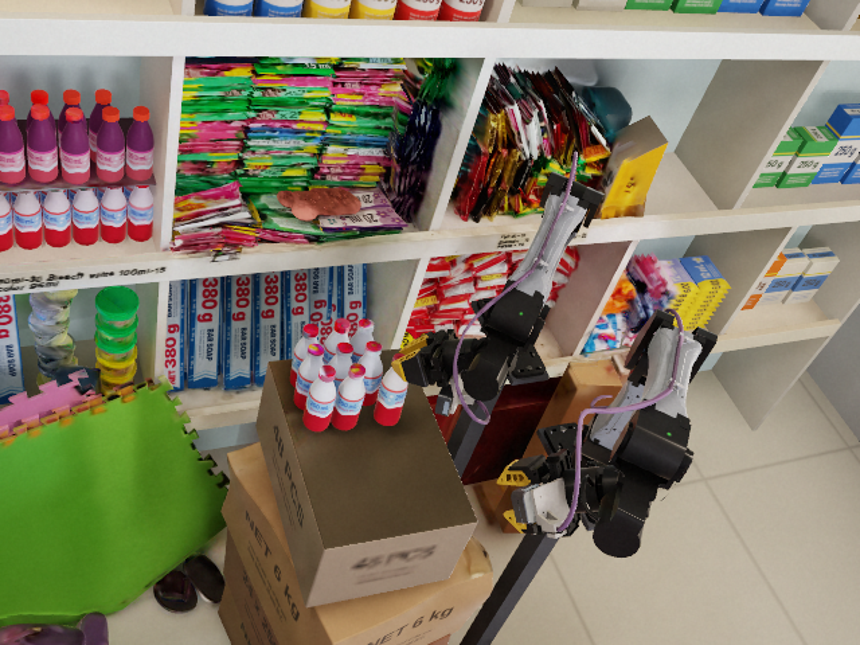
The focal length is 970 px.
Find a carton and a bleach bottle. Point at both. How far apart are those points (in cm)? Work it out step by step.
Carton: pixel (405, 496), depth ~ 161.4 cm
Bleach bottle: pixel (393, 402), depth ~ 163.7 cm
Offset across the image ~ 15.6 cm
Depth offset = 163.7 - 161.4 = 2.3 cm
Distance = sqrt(offset across the image**2 + depth offset**2) = sqrt(15.6**2 + 2.3**2) = 15.8 cm
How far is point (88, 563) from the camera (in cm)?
221.7
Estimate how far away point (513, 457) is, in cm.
283.5
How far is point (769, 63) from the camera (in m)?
2.137
